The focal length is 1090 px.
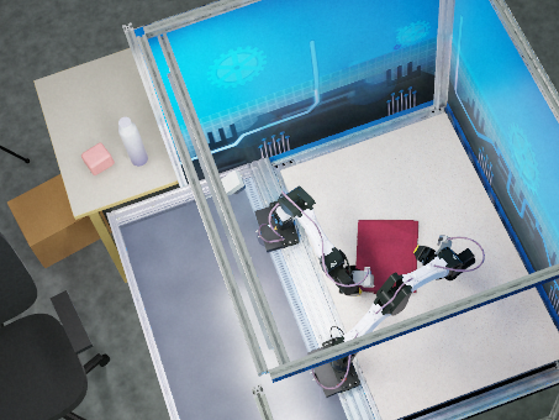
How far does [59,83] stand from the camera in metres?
4.608

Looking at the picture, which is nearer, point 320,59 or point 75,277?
point 320,59

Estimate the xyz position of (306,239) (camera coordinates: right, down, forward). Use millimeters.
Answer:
(105, 112, 4199)

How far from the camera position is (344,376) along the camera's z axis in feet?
12.366

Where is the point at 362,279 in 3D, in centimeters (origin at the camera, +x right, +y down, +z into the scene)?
(29.7, 25.0, 390.1)

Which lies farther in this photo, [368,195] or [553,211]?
[368,195]

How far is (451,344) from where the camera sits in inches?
154.08

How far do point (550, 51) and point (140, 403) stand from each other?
262.8 centimetres

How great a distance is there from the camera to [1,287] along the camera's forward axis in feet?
13.797

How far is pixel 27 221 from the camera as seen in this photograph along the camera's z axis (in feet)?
16.227

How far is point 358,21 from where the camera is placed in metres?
3.815

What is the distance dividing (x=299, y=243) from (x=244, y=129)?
0.485 m

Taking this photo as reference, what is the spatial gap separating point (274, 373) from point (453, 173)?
163.1 centimetres

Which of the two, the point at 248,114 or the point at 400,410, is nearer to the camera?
the point at 400,410

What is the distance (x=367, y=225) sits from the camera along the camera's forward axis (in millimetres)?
4158

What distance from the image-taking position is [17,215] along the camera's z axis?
4.966 metres

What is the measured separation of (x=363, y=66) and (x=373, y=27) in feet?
0.697
